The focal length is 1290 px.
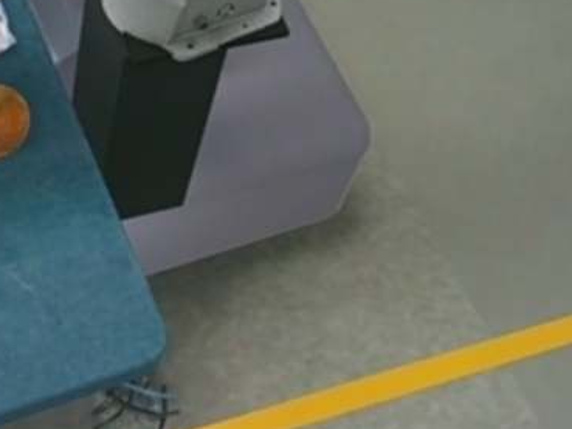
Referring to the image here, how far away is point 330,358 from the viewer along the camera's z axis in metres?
2.239

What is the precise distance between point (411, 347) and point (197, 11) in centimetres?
95.5

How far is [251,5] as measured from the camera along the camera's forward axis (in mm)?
1581

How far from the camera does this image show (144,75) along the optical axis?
5.215 feet

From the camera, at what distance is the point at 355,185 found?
243.6 centimetres

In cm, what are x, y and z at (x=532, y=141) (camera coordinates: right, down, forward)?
(49.5, -14.6, 258.0)

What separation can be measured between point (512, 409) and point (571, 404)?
11.4 centimetres

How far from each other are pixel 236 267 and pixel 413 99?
0.548 meters

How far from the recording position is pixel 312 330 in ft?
7.412

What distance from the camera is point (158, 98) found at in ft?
5.408

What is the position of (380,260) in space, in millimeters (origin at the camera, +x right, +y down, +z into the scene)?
(173, 85, 2362)

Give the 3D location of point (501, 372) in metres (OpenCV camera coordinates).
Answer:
(0.383, 0.281, 2.297)

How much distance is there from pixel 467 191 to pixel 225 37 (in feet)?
3.349

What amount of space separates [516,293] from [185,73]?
1.001 meters

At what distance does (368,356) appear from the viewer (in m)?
2.256

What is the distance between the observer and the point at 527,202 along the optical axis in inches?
98.46

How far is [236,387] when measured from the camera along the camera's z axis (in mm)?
2174
